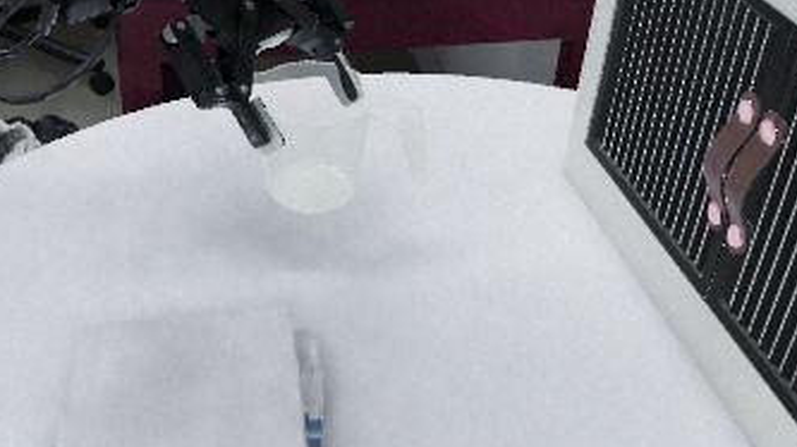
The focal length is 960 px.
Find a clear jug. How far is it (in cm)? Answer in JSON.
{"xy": [319, 170], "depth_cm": 64.8}
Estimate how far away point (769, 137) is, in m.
0.550
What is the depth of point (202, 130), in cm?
83.8
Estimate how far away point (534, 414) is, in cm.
60.0
